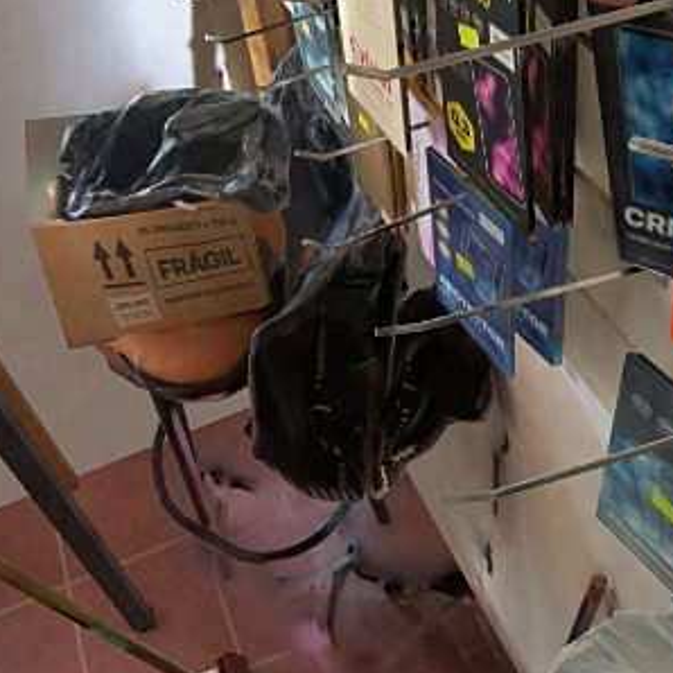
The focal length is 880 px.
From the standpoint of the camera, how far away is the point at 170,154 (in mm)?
1116

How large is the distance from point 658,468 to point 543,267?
0.507ft

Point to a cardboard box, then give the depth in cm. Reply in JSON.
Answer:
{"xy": [82, 274], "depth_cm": 115.3}

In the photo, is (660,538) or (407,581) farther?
(407,581)

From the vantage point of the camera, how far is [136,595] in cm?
175.4

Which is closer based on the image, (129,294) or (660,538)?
(660,538)

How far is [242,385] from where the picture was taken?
4.227ft

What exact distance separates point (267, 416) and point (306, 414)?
0.175ft

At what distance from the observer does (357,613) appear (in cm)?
183.7

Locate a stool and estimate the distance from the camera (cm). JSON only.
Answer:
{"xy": [195, 353], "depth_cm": 128.6}

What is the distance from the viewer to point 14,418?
1.246 m

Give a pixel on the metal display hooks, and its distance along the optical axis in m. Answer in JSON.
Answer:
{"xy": [536, 37], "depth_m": 0.354}

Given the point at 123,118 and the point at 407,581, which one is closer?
the point at 123,118

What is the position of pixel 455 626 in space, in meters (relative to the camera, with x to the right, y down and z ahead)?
(0.214, 0.550, 1.807)

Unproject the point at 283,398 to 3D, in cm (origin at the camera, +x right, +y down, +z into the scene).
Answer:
(-7.3, 7.8, 115.4)

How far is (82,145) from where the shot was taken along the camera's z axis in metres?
1.151

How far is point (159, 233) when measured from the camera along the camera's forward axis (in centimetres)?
110.7

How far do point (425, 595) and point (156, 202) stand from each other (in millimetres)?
1095

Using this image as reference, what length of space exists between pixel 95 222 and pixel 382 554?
1079 mm

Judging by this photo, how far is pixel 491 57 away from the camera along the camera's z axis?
17.82 inches
